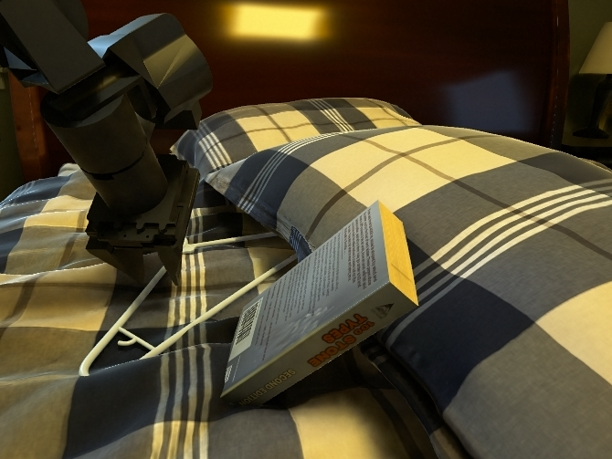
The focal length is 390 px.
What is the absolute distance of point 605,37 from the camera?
1.486 metres

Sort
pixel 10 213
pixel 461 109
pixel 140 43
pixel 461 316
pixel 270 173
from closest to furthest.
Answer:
pixel 461 316
pixel 140 43
pixel 270 173
pixel 10 213
pixel 461 109

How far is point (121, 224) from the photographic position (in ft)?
1.116

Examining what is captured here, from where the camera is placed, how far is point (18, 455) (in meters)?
0.241

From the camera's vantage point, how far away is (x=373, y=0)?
120.5cm

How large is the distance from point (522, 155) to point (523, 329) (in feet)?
0.792

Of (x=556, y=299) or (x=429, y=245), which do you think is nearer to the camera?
(x=556, y=299)

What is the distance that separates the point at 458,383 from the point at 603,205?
186 mm

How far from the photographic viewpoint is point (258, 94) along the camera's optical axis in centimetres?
116.6

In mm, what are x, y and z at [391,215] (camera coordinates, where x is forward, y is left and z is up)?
(309, -67, 11)

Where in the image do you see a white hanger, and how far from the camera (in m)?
(152,284), 0.432 m

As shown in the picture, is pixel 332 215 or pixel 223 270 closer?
pixel 332 215

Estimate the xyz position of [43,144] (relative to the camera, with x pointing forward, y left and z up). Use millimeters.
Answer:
(1070, 723, 233)

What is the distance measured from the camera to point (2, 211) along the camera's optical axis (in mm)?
619

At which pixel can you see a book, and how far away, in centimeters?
(366, 280), 24.0 centimeters

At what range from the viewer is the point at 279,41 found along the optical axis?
115.5 cm

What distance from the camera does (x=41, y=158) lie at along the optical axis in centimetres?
105.7

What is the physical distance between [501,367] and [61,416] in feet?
0.928

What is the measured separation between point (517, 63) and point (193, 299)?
53.31 inches
